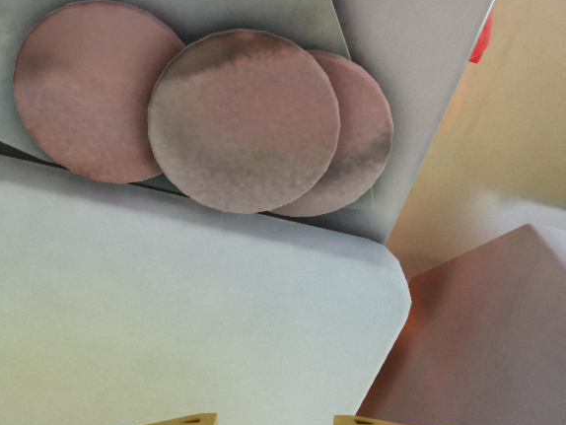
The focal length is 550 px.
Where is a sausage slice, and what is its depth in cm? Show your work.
Pixel: (209, 109)
Endpoints: (147, 121), (340, 121)
Span in pixels = 340 - 147 = 193 px
Actual span ≈ 6.2 cm
Distance = focal length * actual span / span in pixels = 550 * 6.2 / 193 = 17.7 cm
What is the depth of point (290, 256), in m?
0.20
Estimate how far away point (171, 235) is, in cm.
19.8
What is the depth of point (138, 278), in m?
0.21
